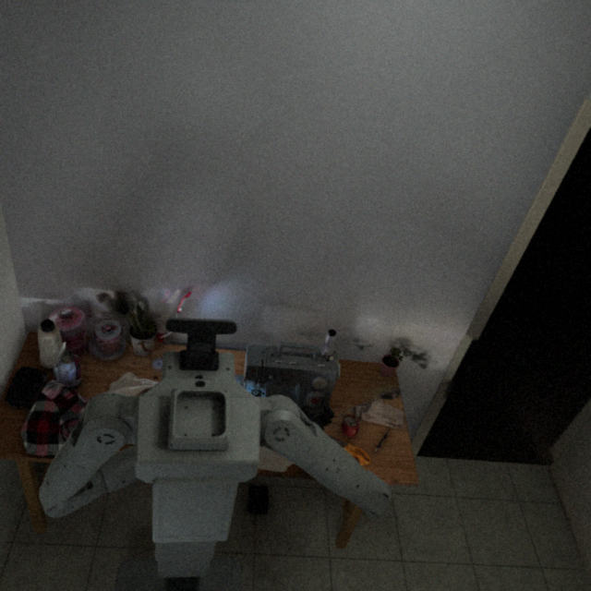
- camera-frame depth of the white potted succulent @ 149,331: 2.48m
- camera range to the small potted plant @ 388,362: 2.68m
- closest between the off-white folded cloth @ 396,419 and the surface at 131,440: the surface at 131,440
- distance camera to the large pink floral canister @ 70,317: 2.39m
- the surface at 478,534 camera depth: 3.03m
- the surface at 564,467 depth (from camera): 3.23m
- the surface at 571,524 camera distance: 3.13m
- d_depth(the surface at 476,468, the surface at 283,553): 0.54m
